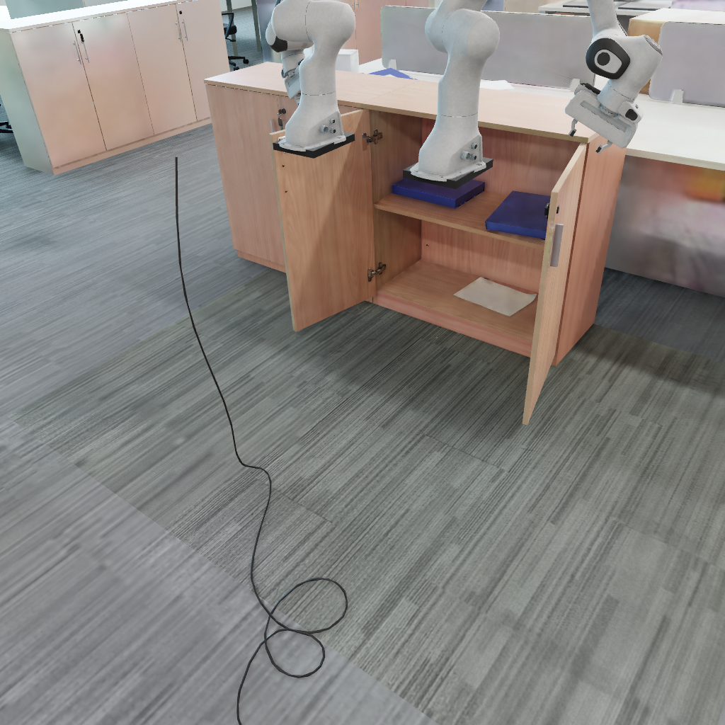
**Question:** What's the z-distance of pixel column 403, row 286 from the camera?
**Answer:** 3.00 m

**Question:** Please report the distance between the lens and the cabinet door near column 562, row 221.
**Answer:** 1.95 m

**Question:** What distance is the white paper near column 508, row 298 from the camera at?
**Answer:** 2.87 m

**Question:** I want to know how far pixel column 653, row 483 is from the camera.
**Answer:** 2.05 m

**Question:** Pixel column 304, row 134 vs pixel column 584, row 23: is the first one nearer the camera? Yes or no?
**Answer:** Yes

